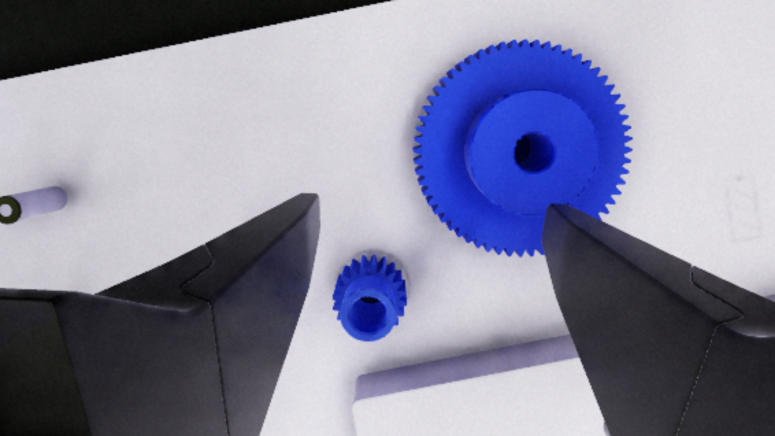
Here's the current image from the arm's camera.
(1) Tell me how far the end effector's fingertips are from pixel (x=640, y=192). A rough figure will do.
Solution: 8 centimeters.
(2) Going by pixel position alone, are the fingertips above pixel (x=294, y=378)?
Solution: Yes.
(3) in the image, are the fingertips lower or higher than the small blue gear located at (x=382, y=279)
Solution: Higher.
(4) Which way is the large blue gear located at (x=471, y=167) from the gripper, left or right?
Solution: Right.
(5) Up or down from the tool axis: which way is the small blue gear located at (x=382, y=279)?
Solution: Down.
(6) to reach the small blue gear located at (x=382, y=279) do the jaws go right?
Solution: No.
